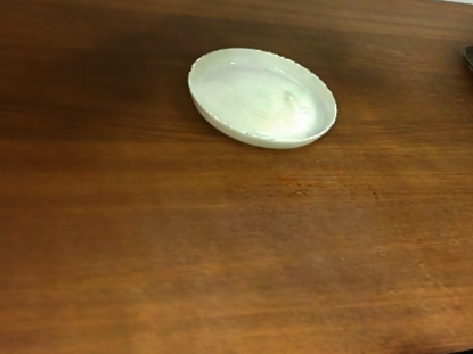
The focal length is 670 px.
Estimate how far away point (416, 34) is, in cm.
112.7
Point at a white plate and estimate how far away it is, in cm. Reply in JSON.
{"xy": [295, 104], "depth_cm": 84.5}
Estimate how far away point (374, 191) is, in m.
0.76
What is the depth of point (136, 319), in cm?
54.1
